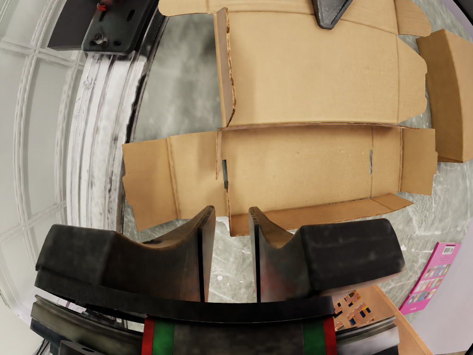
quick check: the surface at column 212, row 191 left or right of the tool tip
left

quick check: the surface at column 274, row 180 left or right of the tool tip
right

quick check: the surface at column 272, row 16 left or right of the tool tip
right

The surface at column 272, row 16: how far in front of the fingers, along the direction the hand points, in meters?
0.088 m

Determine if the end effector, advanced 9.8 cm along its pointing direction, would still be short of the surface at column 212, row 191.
nope

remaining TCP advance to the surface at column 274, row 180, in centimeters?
5.9 cm

